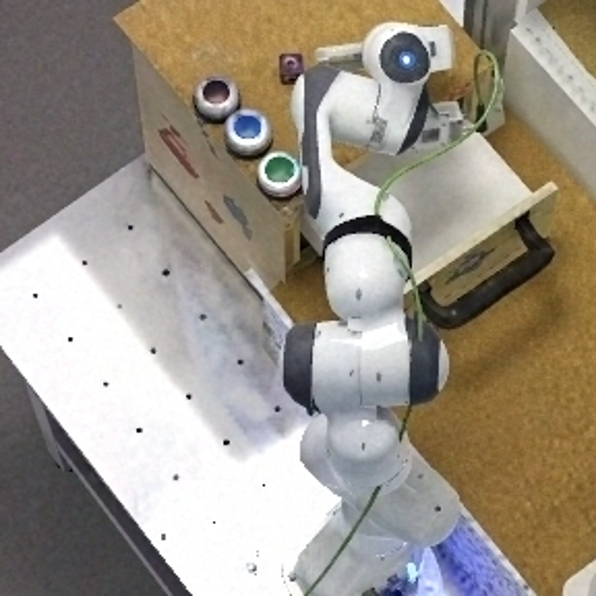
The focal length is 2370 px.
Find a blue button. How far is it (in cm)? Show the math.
Pixel: (251, 152)
Endpoints: (248, 107), (248, 160)
Size in pixels = 160 - 107 = 53 px
Real size ≈ 7.8 cm
Depth = focal length × real size / size in pixels = 2370 × 7.8 / 53 = 348.8 cm
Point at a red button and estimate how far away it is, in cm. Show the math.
Pixel: (224, 112)
Endpoints: (198, 116), (232, 83)
Size in pixels = √((232 - 198)² + (116 - 83)²) = 47 px
Real size ≈ 7.0 cm
Depth = focal length × real size / size in pixels = 2370 × 7.0 / 47 = 353.0 cm
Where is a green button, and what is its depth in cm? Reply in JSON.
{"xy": [282, 191], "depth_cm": 342.3}
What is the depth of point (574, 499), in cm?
354.6
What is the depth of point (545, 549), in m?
3.51
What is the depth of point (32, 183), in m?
4.80
